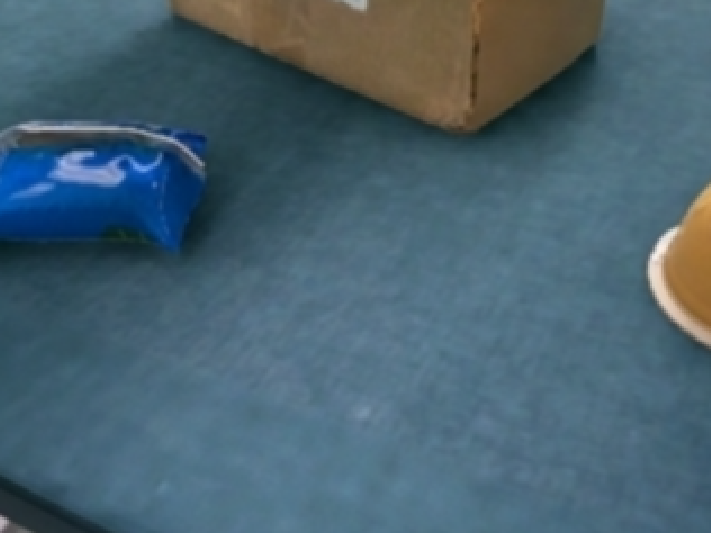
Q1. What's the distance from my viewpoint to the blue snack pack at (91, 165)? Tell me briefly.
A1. The range from the camera to the blue snack pack at (91, 165) is 0.373 m.

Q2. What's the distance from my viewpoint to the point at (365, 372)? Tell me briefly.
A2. The range from the camera to the point at (365, 372) is 0.334 m.

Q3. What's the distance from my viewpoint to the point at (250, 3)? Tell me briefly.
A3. The range from the camera to the point at (250, 3) is 0.499 m.

